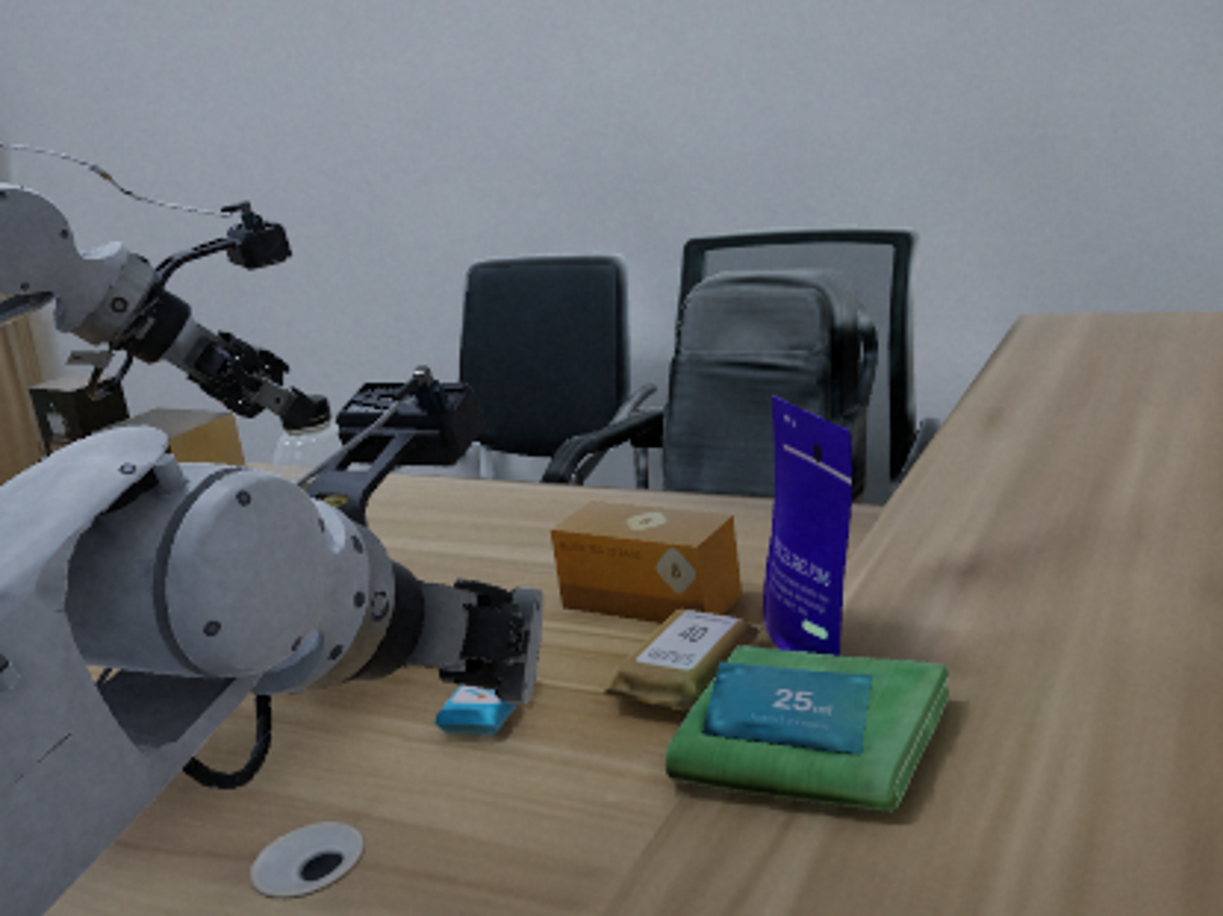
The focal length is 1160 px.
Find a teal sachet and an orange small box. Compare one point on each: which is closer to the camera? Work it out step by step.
Teal sachet: pixel (747, 690), depth: about 83.7 cm
Orange small box: pixel (623, 581), depth: about 102.5 cm
Depths: 83.7 < 102.5
Closer: teal sachet
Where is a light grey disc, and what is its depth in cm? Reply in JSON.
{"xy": [278, 870], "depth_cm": 75.3}
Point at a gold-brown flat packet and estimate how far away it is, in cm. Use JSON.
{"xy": [673, 649], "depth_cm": 91.1}
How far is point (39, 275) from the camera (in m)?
0.824
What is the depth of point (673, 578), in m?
0.997
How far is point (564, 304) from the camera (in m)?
2.414
